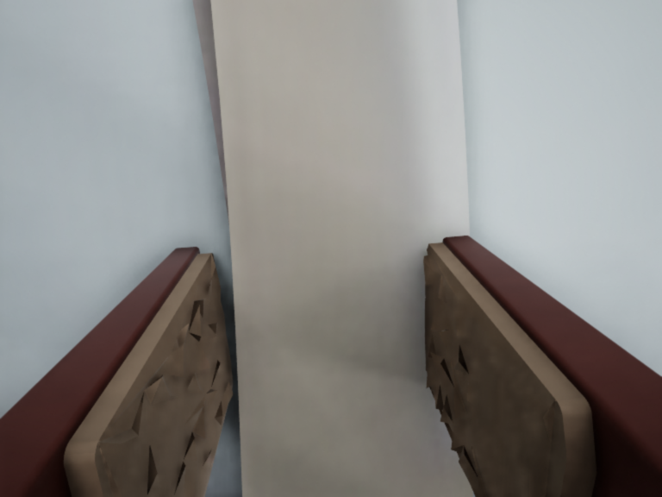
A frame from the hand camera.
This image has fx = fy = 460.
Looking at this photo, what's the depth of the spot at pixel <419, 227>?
61 millimeters
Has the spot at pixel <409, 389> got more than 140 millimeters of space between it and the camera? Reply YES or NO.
NO
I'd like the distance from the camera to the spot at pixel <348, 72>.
55 millimeters
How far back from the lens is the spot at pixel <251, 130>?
56 millimeters
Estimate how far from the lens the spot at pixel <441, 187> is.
60 millimeters
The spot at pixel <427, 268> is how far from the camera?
60 millimeters
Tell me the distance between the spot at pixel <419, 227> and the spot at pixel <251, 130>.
25 millimeters
